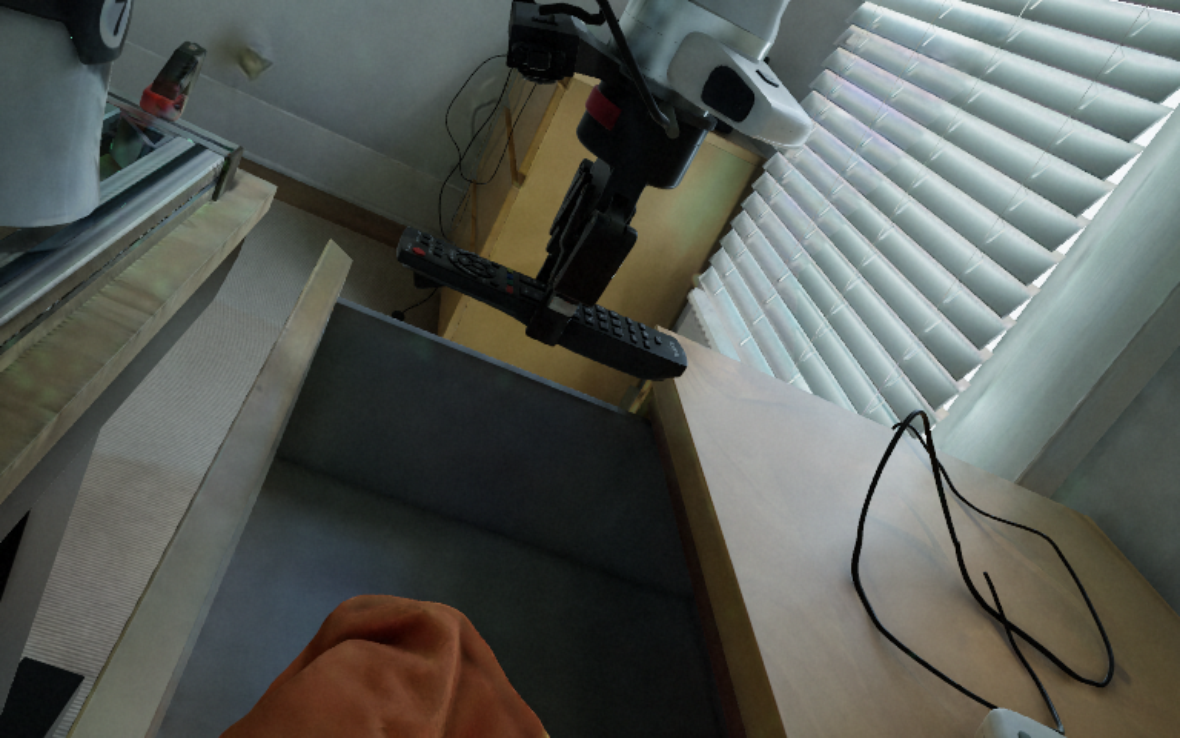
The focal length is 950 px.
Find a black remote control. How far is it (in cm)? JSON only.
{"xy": [517, 302], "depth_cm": 61.0}
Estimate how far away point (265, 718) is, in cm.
41.1
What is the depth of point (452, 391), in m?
0.787
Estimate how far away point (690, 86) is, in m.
0.531
